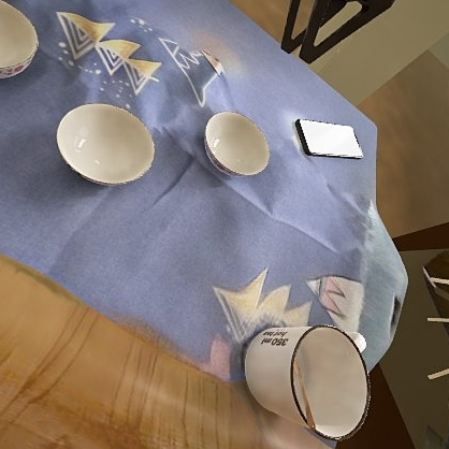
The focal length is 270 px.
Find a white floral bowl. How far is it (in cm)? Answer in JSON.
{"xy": [115, 149], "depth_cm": 30.4}
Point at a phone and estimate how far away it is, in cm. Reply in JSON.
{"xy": [321, 136], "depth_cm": 46.2}
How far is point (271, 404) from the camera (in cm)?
25.3
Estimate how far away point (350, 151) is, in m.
0.48
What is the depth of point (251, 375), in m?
0.27
